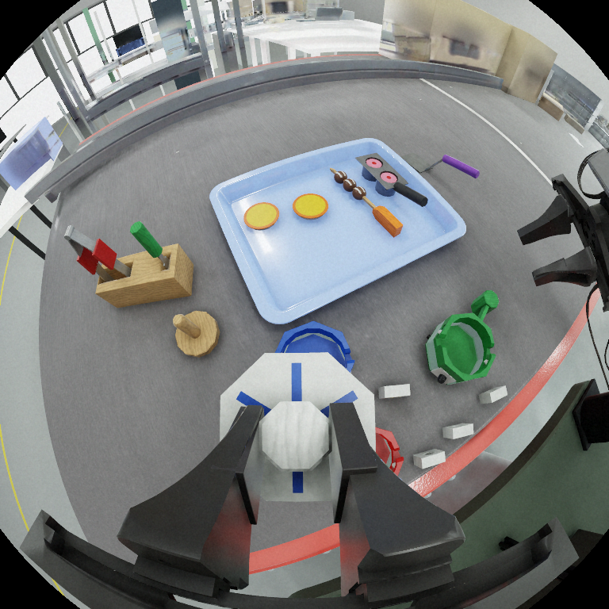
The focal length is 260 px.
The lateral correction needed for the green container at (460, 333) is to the right.
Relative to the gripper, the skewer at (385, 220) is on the right.
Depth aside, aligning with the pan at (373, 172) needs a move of 12 cm right and 16 cm up.
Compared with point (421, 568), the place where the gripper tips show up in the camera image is higher.
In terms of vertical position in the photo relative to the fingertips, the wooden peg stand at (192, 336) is further up.
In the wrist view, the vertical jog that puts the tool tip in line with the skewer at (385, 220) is 8 cm up.
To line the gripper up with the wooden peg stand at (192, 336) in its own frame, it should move 13 cm left and 5 cm down.
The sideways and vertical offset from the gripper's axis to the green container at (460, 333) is 20 cm right and 5 cm down.
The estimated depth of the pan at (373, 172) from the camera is 38 cm.
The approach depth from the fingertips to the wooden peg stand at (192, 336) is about 18 cm.
